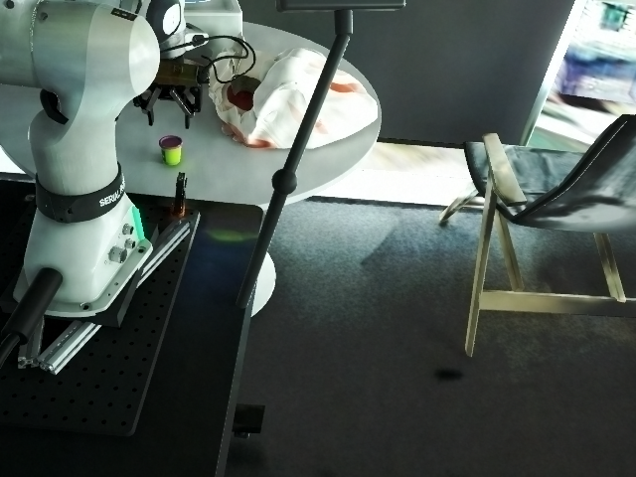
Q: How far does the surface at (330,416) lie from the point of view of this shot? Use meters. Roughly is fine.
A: The surface at (330,416) sits about 1.7 meters away.
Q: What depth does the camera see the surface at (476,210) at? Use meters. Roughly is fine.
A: Approximately 2.5 meters.
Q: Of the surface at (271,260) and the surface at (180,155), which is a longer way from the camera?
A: the surface at (271,260)
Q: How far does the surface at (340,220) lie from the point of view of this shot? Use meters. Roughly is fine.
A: 2.4 meters.
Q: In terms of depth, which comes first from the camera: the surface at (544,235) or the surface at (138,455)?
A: Looks like the surface at (138,455).
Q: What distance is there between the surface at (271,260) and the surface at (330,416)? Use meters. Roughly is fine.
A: roughly 0.7 meters
